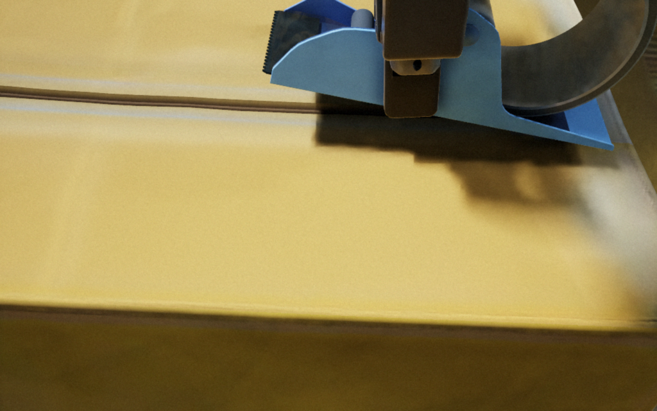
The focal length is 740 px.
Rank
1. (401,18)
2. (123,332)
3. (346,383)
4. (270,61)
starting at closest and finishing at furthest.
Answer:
(401,18), (123,332), (346,383), (270,61)

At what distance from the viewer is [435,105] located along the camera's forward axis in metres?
0.302

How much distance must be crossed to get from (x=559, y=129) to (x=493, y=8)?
13.1 cm

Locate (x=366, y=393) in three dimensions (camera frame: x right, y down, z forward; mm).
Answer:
(15, 75, 296)

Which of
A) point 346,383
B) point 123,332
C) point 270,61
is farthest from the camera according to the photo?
point 270,61

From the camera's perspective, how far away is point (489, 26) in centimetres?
28.3

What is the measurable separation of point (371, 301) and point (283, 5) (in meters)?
0.208

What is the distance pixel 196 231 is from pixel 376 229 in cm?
6.9

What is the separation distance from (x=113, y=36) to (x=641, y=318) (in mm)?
281

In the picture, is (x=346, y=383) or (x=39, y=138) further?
(x=39, y=138)

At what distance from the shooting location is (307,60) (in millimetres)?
297

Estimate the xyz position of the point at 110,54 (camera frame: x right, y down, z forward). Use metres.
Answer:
(-0.108, -0.075, 0.370)

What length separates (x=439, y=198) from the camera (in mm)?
308

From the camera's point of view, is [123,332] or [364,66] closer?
[123,332]

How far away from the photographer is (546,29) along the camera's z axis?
0.407 meters

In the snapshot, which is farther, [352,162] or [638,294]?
[352,162]

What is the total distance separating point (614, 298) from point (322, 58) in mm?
144

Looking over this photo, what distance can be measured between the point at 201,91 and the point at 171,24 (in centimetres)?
6.0

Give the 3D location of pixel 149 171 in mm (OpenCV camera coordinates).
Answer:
(-74, -14, 309)

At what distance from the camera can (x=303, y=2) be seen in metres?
0.339

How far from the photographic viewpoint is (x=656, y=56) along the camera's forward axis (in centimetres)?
58.9

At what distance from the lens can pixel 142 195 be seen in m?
0.297

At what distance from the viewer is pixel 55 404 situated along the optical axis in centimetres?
30.3
